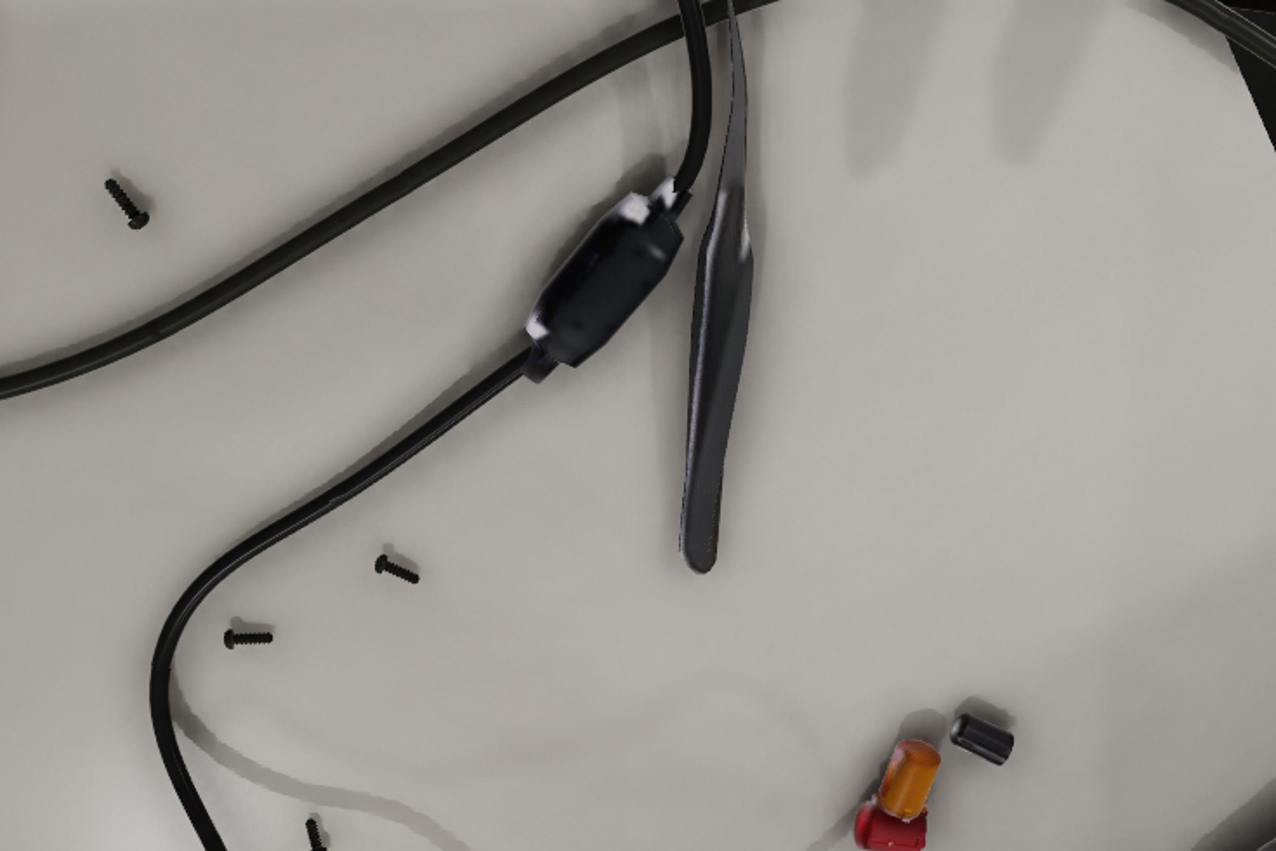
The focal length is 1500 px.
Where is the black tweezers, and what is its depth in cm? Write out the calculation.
Position in the image: (723, 287)
Endpoints: (695, 572), (745, 73)
Size in pixels = √((745 - 695)² + (572 - 73)²) = 501 px
True size ≈ 9.5 cm
Depth = focal length · true size / size in pixels = 1500 · 9.5 / 501 = 28.4 cm
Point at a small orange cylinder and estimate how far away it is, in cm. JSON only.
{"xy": [898, 787], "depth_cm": 32.0}
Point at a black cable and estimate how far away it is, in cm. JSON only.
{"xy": [639, 221], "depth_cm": 26.2}
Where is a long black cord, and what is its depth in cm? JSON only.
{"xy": [533, 106], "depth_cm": 25.6}
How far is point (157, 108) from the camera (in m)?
0.255
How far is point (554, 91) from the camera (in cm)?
25.5
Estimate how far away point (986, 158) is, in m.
0.273
